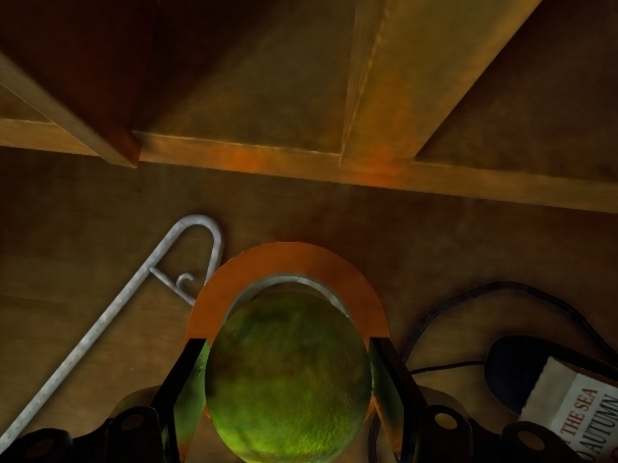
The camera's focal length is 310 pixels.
How far does the hand have to reach forward to get level with the white clothes hanger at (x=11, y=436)?
(A) 11 cm (B) 5 cm
B

Which horizontal and vertical shift centers the end effector on the white clothes hanger?
(A) right: 19 cm; down: 10 cm (B) right: 19 cm; up: 10 cm (C) left: 19 cm; down: 10 cm (D) left: 19 cm; up: 10 cm
C

